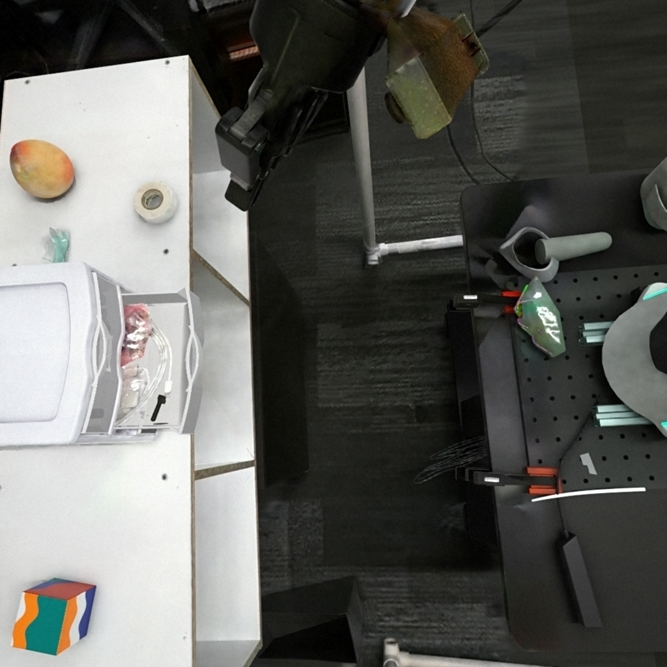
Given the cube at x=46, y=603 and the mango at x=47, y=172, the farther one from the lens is the mango.
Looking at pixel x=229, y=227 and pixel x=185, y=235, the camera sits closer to pixel x=185, y=235.
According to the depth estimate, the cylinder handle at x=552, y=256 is 65.2 centimeters from the camera.
